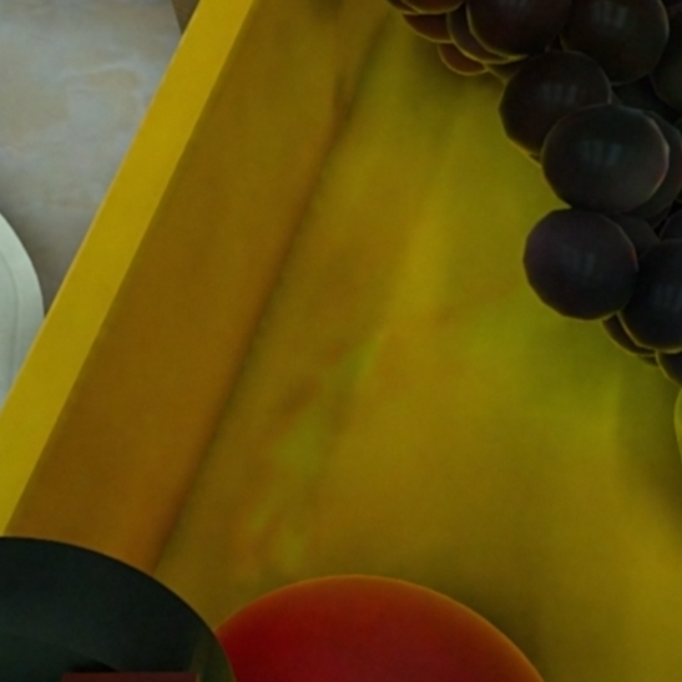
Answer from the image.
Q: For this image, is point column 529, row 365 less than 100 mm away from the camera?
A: No.
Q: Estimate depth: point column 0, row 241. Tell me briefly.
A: 201 mm.
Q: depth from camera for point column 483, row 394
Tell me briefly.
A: Looks like 221 mm.
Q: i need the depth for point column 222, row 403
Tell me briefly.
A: Close to 219 mm.
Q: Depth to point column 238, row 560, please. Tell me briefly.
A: 211 mm from the camera.
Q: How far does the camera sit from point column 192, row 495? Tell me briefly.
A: Looks like 215 mm.
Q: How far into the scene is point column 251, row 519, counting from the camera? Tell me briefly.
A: Looks like 214 mm.
